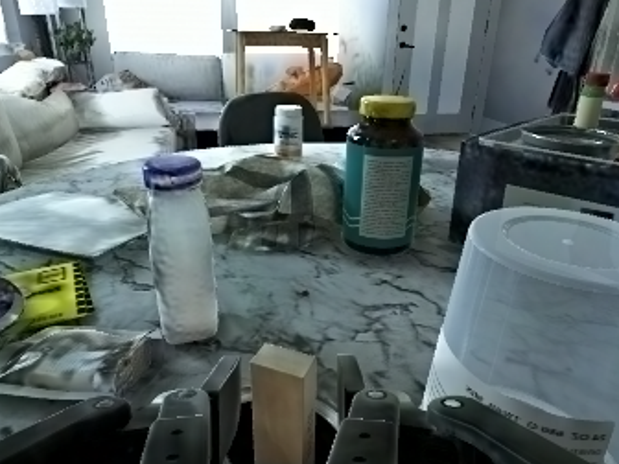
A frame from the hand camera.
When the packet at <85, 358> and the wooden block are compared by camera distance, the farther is the packet.
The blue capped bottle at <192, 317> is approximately 4.2 centimeters in width.
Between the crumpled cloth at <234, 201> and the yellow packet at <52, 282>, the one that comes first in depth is the yellow packet.
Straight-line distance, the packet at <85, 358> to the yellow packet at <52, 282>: 15.9 centimeters.
